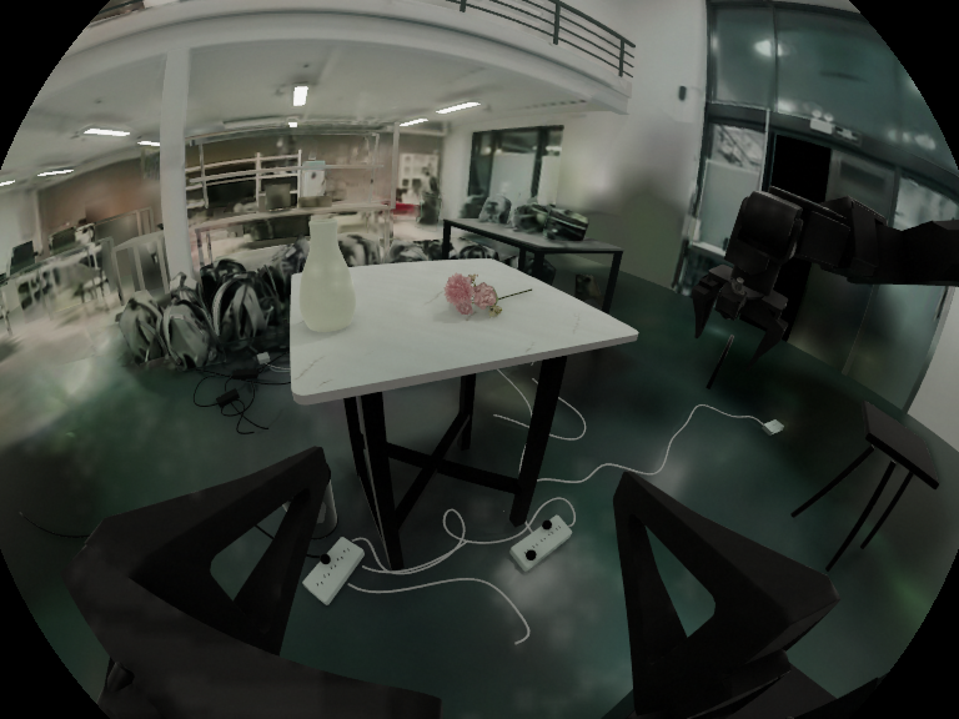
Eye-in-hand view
Prompt: What is the current distance between the fingertips and the surface at (x=743, y=266)?
Response: 382 mm

Prompt: What's the left-right separation from the fingertips to the surface at (x=754, y=202)?
Response: right by 290 mm

Prompt: Give the lateral move that would center the gripper on the surface at (x=738, y=255).
Response: right by 283 mm

